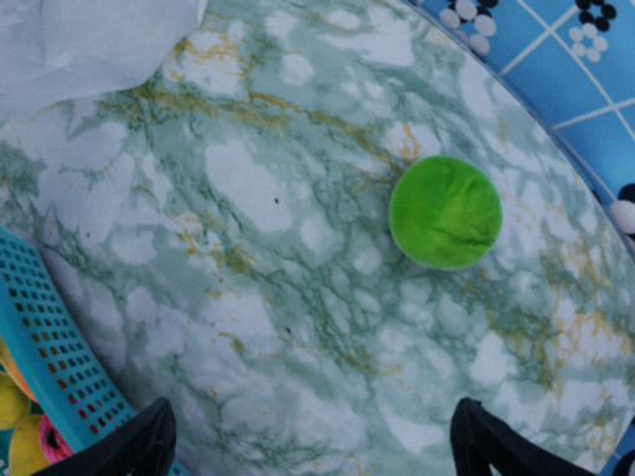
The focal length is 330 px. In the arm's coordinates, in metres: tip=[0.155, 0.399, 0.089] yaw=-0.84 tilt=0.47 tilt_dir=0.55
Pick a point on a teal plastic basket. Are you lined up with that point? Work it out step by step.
Teal plastic basket: pixel (42, 382)
Spot straight below the gripper: (297, 339)
Gap right in the image ~ -0.127 m
Gap up in the image ~ -0.010 m
Image right, in the arm's axes = (cos(yaw), sin(yaw)) = (cos(-0.84), sin(-0.84)) = (0.667, -0.745)
Image up, in the arm's axes = (-sin(yaw), cos(yaw)) = (0.745, 0.667)
Move = gap right * image right + gap up * image up = -0.127 * (0.667, -0.745) + (-0.010) * (0.745, 0.667) = (-0.092, 0.088) m
New position = tip + move = (0.155, 0.399) + (-0.092, 0.088) = (0.063, 0.487) m
Length of the move = sqrt((-0.092)**2 + 0.088**2) = 0.127 m
Lined up (within 0.02 m)? 0.127 >= 0.02, so no
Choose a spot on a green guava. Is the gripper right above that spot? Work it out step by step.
Green guava: pixel (455, 227)
Spot straight below the gripper: (297, 339)
Gap right in the image ~ 0.083 m
Gap up in the image ~ 0.072 m
Image right, in the arm's axes = (cos(yaw), sin(yaw)) = (cos(-0.84), sin(-0.84)) = (0.667, -0.745)
Image up, in the arm's axes = (-sin(yaw), cos(yaw)) = (0.745, 0.667)
Move = gap right * image right + gap up * image up = 0.083 * (0.667, -0.745) + 0.072 * (0.745, 0.667) = (0.109, -0.014) m
New position = tip + move = (0.155, 0.399) + (0.109, -0.014) = (0.264, 0.385) m
Length of the move = sqrt(0.109**2 + (-0.014)**2) = 0.110 m
Lined up (within 0.02 m)? 0.110 >= 0.02, so no
